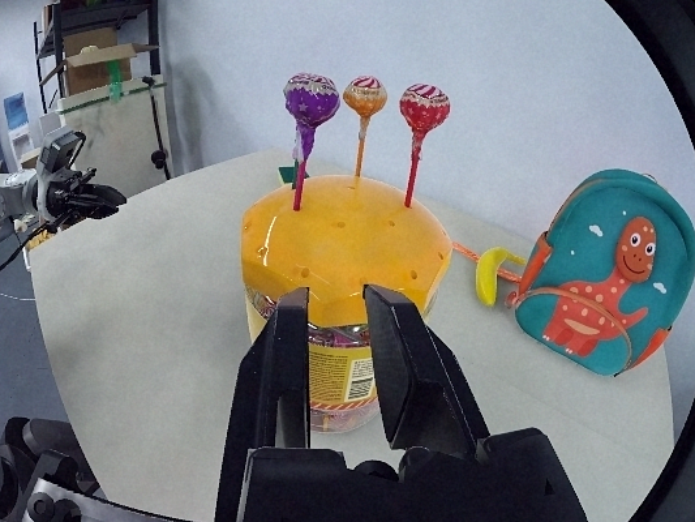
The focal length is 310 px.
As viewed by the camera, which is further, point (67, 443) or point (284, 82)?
point (284, 82)

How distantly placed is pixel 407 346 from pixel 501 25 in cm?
70.0

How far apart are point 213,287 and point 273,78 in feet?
2.44

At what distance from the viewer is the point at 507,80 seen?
0.51m

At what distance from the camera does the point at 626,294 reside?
11.76 inches

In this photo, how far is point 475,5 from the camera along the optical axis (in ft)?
1.51

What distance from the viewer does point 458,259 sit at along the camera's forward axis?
0.55 meters

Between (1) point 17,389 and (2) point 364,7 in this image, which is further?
(1) point 17,389

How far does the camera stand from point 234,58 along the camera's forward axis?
892mm

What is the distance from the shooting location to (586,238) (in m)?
0.32

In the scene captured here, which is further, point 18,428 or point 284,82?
point 284,82

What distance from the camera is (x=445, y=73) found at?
581 millimetres

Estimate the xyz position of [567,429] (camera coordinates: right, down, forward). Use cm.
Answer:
(28.0, 20.6, 28.3)

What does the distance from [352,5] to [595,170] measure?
670 mm

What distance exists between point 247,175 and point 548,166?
0.73m

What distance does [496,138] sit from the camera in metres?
0.59

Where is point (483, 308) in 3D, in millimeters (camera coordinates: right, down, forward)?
(211, 72, 451)
